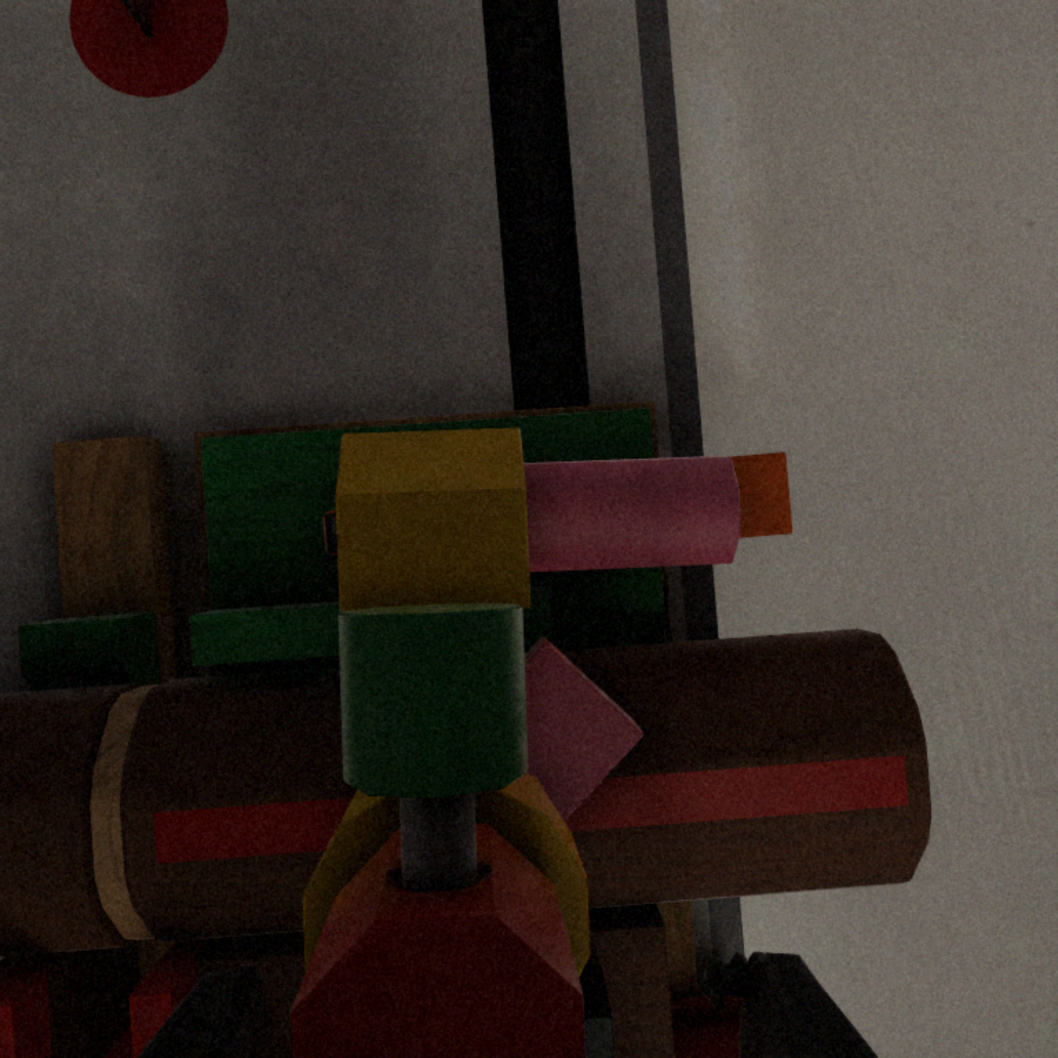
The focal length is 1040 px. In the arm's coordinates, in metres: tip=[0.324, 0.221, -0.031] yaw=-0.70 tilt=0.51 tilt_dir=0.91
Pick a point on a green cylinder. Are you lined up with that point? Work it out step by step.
Green cylinder: at (455, 745)
Going straight down, the gripper lands at: (489, 948)
Offset right in the picture ≈ -0.002 m
Offset up in the picture ≈ 0.027 m
Picture right, in the arm's axes = (cos(yaw), sin(yaw)) = (cos(-0.70), sin(-0.70)) = (0.765, -0.644)
Picture up, in the arm's axes = (-sin(yaw), cos(yaw)) = (0.644, 0.765)
Move = offset right · picture right + offset up · picture up = -0.002 · (0.765, -0.644) + 0.027 · (0.644, 0.765) = (0.016, 0.022) m
New position = tip + move = (0.324, 0.221) + (0.016, 0.022) = (0.340, 0.243) m
Distance to move = √(0.016² + 0.022²) = 0.027 m
Lined up (within 0.02 m)? 0.027 ≥ 0.02, so no
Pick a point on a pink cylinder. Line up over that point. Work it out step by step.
Pink cylinder: at (699, 507)
Going straight down, the gripper lands at: (489, 948)
Offset right in the picture ≈ 0.030 m
Offset up in the picture ≈ 0.049 m
Picture right, in the arm's axes = (cos(yaw), sin(yaw)) = (cos(-0.70), sin(-0.70)) = (0.765, -0.644)
Picture up, in the arm's axes = (-sin(yaw), cos(yaw)) = (0.644, 0.765)
Move = offset right · picture right + offset up · picture up = 0.030 · (0.765, -0.644) + 0.049 · (0.644, 0.765) = (0.055, 0.018) m
New position = tip + move = (0.324, 0.221) + (0.055, 0.018) = (0.379, 0.239) m
Distance to move = √(0.055² + 0.018²) = 0.058 m
Lined up already (within 0.02 m)? 0.058 ≥ 0.02, so no
